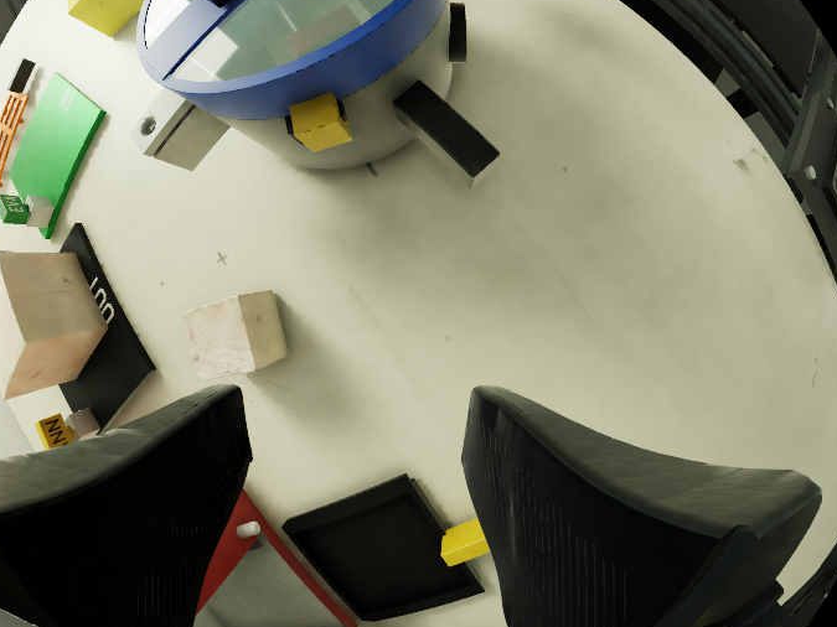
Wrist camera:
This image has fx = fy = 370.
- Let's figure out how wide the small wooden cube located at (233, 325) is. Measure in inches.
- It's about 1.5 inches across.
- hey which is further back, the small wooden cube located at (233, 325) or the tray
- The tray sits farther back.
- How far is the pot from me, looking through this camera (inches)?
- The depth is 5.3 inches.
